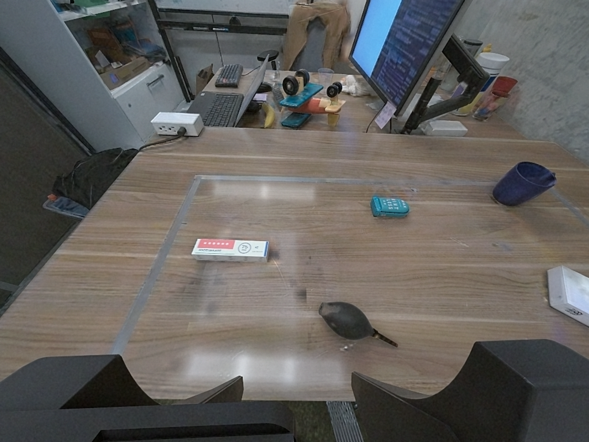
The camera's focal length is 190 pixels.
Relative to the camera, is the spot at pixel (565, 290) farther off than the black air blower @ (349, 322)?
Answer:
yes
Is distance camera to the toothpaste box @ (204, 248) smaller than 20 cm?
Answer:
no
Measure how far the laptop @ (222, 111) and the toy aeroplane @ (295, 103) are from each other.
Answer:
about 33.5 cm
What's the distance to the dark blue mug @ (524, 190) from the camera position?
Answer:
about 46.3 cm
